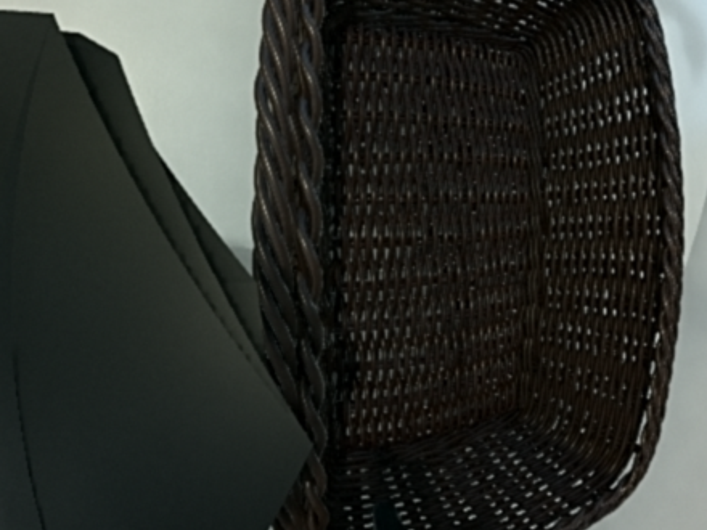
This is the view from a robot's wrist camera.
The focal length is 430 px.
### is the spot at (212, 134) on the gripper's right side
no

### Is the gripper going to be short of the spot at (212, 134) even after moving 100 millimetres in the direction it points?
no

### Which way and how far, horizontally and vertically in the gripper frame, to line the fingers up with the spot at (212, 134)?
46 millimetres to the left, 137 millimetres up

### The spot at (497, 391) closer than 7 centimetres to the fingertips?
no

